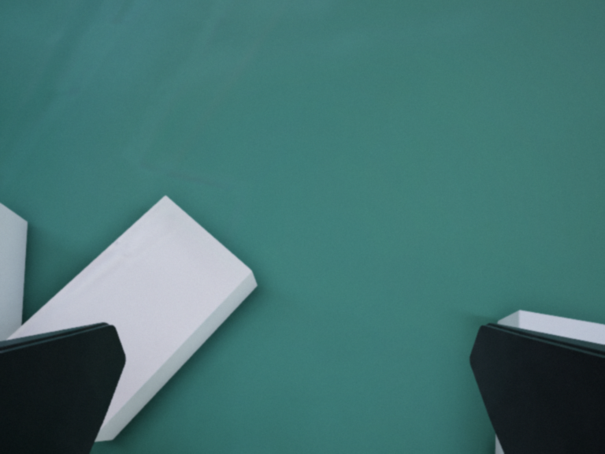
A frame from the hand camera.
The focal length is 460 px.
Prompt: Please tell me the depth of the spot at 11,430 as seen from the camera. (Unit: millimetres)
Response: Around 62 mm.

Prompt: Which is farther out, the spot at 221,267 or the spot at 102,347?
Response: The spot at 221,267.

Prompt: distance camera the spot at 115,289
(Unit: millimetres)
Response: Around 245 mm.

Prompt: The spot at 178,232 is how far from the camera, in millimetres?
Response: Around 257 mm.

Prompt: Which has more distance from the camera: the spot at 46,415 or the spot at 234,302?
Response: The spot at 234,302.

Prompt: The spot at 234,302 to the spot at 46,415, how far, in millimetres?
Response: Around 190 mm.

